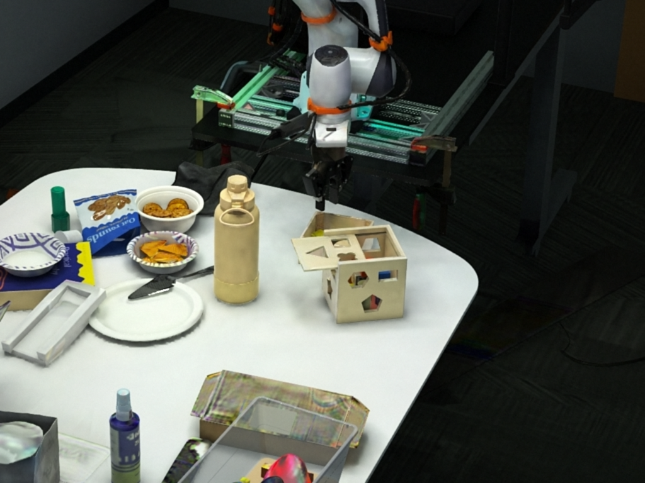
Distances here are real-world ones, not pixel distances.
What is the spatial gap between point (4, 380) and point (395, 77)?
101.9 cm

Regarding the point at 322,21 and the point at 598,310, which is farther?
the point at 598,310

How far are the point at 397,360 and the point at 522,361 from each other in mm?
1395

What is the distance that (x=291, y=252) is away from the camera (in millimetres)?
3735

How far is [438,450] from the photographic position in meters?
4.362

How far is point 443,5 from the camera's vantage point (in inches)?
177.49

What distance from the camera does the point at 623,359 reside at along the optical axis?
4747 mm

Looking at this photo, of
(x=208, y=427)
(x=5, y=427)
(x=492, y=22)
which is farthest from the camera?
(x=492, y=22)

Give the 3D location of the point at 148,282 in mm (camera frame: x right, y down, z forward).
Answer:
(-359, 84, 3584)

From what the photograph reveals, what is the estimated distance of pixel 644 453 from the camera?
4381 mm

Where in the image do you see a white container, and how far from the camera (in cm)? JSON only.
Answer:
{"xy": [72, 304], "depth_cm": 346.8}

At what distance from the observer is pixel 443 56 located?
4387mm

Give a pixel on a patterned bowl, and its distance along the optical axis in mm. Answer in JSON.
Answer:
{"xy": [42, 255], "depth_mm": 3601}

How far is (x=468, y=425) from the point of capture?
4.458 meters

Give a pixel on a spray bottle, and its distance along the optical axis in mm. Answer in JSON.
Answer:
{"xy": [125, 451], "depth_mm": 2965}

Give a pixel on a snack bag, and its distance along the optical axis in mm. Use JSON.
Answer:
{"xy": [98, 221], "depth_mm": 3739}

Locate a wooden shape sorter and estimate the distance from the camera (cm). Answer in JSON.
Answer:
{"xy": [339, 304], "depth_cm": 347.1}

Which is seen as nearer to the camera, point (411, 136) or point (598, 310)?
point (411, 136)

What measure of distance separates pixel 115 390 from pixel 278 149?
2.896 ft

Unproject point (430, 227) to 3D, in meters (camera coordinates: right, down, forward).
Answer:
(0.332, -0.042, 5.343)

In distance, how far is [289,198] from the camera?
3944mm

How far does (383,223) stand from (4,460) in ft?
4.169
